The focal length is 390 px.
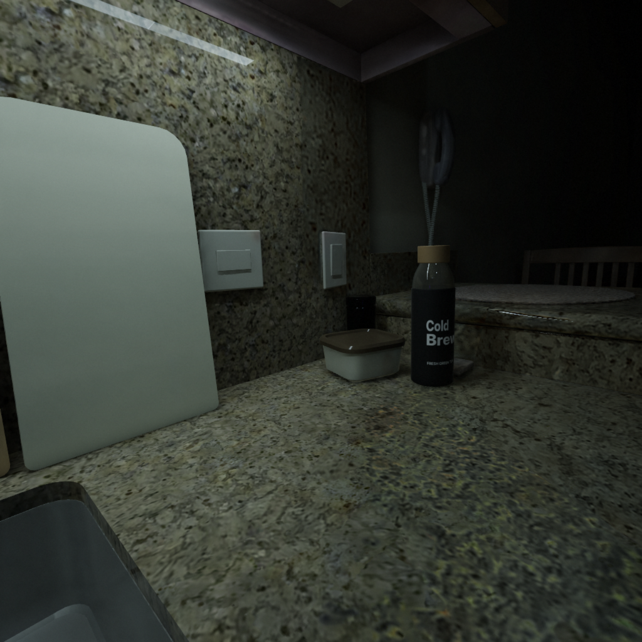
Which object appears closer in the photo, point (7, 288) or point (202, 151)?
point (7, 288)

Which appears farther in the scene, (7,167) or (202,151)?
(202,151)

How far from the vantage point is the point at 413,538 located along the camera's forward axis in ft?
0.997

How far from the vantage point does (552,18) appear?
168.1cm

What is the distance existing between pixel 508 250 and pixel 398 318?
98.8cm

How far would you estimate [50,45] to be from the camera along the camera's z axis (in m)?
0.454

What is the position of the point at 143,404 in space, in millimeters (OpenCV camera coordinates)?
(-233, 110, 504)

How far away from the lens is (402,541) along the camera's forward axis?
302mm

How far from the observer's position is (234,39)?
61.7 centimetres

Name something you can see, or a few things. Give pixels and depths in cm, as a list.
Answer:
- bottle [430, 369]: 63.1 cm
- chair [558, 254]: 150.5 cm
- food box [362, 347]: 64.9 cm
- round placemat [500, 293]: 87.1 cm
- cutting board [88, 232]: 47.2 cm

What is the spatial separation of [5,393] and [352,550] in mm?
437

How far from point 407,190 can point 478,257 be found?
505 mm

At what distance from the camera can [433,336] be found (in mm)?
621

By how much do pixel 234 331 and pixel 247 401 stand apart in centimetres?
13.1

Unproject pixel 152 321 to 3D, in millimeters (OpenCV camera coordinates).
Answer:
(-227, 0, 518)

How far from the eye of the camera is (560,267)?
150.9cm

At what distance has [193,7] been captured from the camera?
56.5 cm

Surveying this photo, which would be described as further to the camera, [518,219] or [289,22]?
[518,219]
